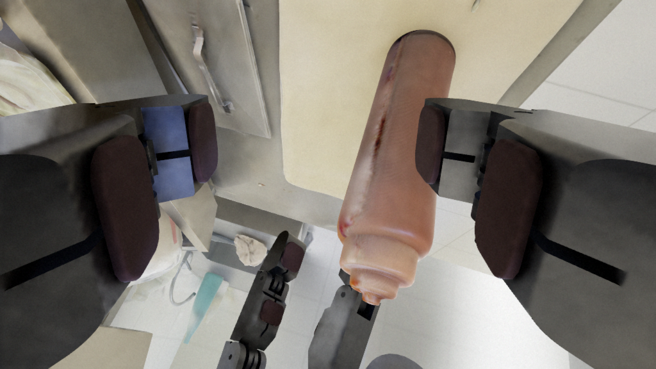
- distance camera to the crumpled rag at pixel 248,246: 109.7 cm
- range the crumpled rag at pixel 248,246 to the spot at pixel 46,29: 92.4 cm
- the reddish sauce squeeze bottle at pixel 404,201 depth: 20.7 cm
- depth order the spot at pixel 127,135 vs the spot at pixel 355,238 - farther: The spot at pixel 355,238
- farther one between the spot at pixel 510,278 and the spot at pixel 72,8: The spot at pixel 72,8
